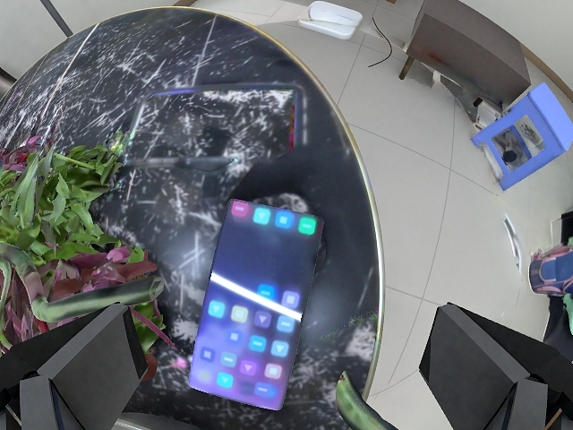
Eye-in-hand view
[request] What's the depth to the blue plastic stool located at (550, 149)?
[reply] 626 mm.
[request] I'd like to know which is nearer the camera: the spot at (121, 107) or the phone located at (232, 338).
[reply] The phone located at (232, 338).
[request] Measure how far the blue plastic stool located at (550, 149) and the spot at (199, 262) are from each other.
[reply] 1282 mm.
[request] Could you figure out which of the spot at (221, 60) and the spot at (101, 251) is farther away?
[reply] The spot at (221, 60).
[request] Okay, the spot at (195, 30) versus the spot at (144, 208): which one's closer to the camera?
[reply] The spot at (144, 208).
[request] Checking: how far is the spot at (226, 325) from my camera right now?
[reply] 151 mm.
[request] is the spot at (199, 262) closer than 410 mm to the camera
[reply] Yes.
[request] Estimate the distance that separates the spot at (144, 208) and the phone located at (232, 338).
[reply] 119 mm.
